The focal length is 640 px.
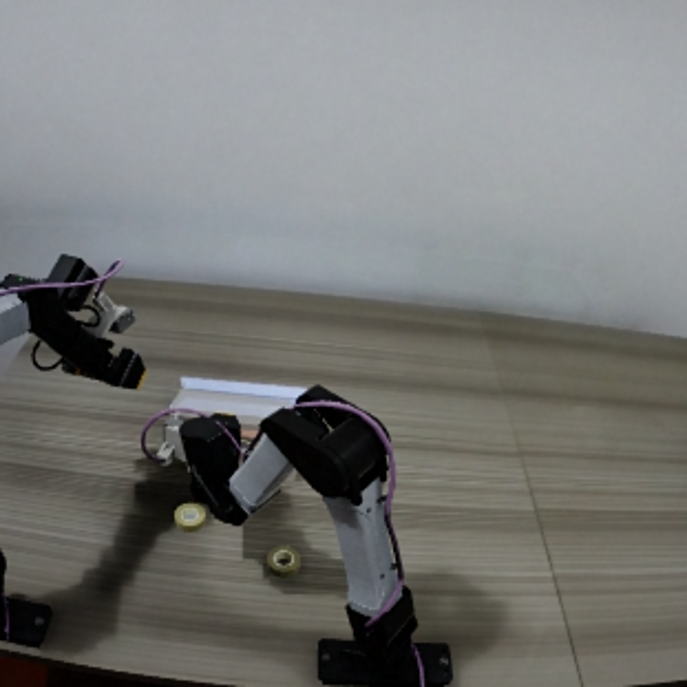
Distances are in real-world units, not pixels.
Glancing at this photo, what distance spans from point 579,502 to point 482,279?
2.682 feet

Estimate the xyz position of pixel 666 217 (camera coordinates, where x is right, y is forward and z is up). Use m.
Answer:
(0.944, 1.706, 0.385)

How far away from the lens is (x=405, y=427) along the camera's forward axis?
1371 mm

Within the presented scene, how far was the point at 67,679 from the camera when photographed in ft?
4.852

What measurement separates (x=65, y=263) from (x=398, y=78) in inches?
40.15

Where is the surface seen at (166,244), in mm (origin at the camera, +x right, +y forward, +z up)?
(-515, 1807, 290)

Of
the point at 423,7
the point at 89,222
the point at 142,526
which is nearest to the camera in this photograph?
the point at 142,526

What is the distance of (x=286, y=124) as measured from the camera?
5.311ft

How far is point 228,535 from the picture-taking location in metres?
1.073

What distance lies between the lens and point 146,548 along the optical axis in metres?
1.026

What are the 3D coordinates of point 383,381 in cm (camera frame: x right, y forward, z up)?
(9.4, 151.1, -8.9)

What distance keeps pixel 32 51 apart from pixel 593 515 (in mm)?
1802

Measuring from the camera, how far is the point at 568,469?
129.5 cm

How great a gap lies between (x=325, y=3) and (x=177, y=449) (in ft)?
3.681

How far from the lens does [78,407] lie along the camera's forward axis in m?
1.321

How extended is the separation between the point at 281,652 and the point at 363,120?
1278 mm

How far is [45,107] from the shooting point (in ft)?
5.196

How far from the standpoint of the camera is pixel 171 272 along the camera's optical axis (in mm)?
1856

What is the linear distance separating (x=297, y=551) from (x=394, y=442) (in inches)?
14.08

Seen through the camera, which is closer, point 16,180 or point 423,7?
point 423,7

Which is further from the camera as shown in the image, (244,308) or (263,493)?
(244,308)

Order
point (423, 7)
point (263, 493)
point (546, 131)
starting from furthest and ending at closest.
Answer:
point (546, 131), point (423, 7), point (263, 493)
